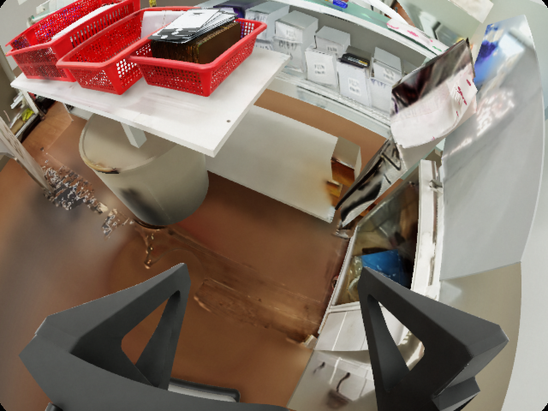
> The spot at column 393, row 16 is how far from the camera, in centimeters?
42.2 centimeters
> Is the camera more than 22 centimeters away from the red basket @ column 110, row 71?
yes
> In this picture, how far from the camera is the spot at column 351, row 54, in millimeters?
465 millimeters
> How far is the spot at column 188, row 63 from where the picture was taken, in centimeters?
27.1 centimeters
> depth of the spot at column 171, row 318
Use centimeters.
9.2 centimeters
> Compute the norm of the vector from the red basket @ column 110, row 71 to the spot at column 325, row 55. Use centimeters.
45.4 centimeters
